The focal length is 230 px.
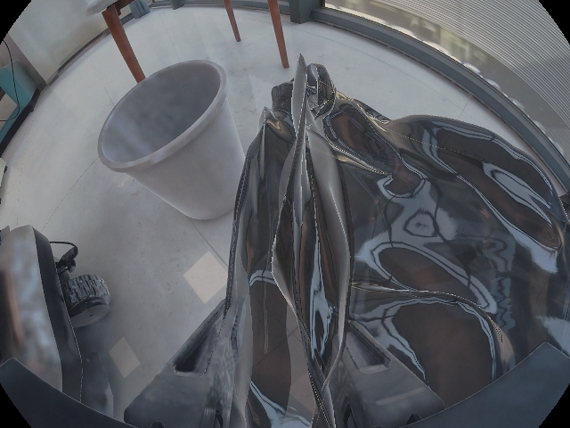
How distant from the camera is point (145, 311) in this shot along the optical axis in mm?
391

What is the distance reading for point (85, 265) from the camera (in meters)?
0.443

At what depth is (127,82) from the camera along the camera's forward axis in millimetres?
773

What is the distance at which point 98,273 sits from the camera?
0.432m

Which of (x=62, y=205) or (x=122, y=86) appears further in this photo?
(x=122, y=86)

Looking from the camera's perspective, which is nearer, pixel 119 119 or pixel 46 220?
pixel 119 119

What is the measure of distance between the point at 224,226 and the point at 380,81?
617 mm

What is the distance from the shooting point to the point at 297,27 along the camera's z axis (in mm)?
779

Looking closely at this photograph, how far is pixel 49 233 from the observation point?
0.502 m

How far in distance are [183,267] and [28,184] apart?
1.218m

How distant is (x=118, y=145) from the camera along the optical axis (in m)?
0.305

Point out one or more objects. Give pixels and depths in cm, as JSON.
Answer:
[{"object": "grey trash bin", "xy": [175, 110], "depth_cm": 39.4}, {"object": "white chair", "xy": [121, 45], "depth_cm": 30.3}]

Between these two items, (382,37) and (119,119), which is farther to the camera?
(382,37)

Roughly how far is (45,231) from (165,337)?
0.682 meters

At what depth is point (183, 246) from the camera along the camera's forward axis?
1.441 feet

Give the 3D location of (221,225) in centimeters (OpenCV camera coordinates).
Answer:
(-12.9, 2.3, 44.9)

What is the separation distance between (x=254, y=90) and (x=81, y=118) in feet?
3.065

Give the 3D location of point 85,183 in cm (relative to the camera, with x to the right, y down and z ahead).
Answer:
(-67.1, -10.3, 55.5)
